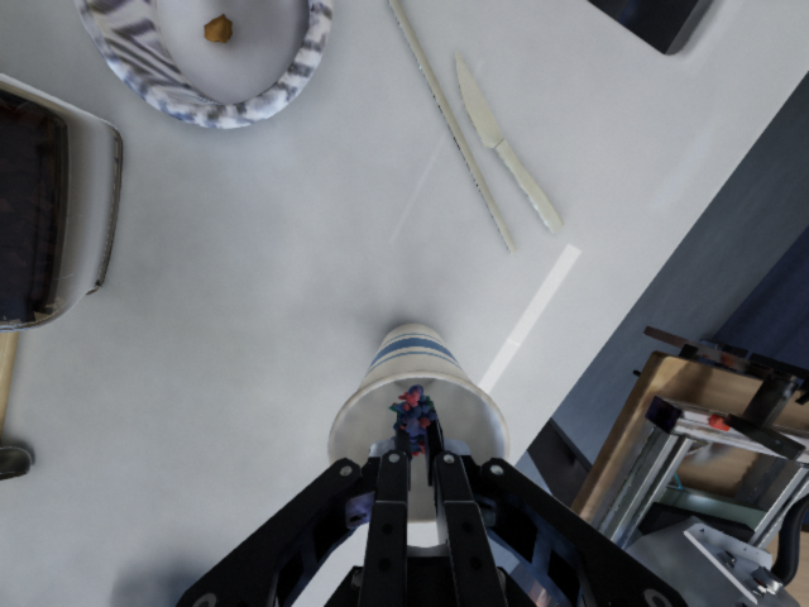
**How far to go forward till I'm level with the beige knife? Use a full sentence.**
The beige knife lies ahead of the gripper tips, along the gripper axis, by 0.08 m.

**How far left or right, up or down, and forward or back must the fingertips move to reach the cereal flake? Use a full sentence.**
The fingertips will meet the cereal flake after a gripper-frame move of 0.13 m to the left, 0.24 m up and 0.08 m forward.

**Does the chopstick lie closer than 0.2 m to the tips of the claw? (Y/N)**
N

